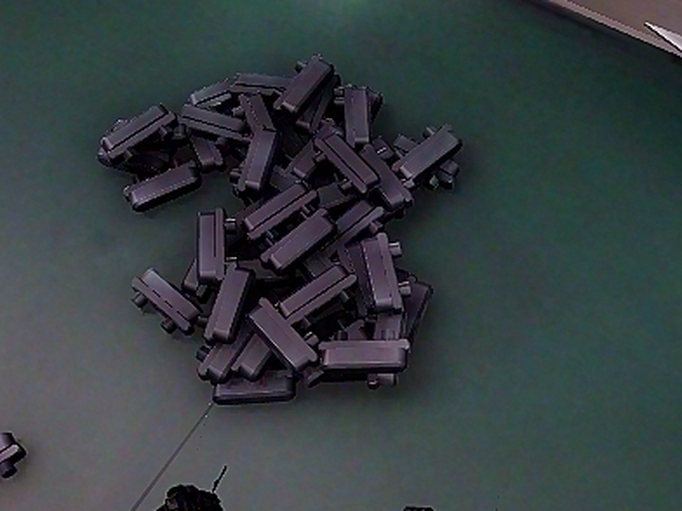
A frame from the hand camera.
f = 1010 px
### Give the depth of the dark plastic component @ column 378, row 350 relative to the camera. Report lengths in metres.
I'd say 0.150 m.

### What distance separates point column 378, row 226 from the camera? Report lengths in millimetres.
I'd estimate 165 mm.

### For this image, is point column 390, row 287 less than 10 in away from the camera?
yep

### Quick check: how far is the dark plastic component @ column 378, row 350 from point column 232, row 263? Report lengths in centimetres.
2.8 cm

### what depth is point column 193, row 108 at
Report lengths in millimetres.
The camera is 179 mm from point column 193, row 108.

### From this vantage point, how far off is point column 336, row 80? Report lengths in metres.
Its depth is about 0.180 m.

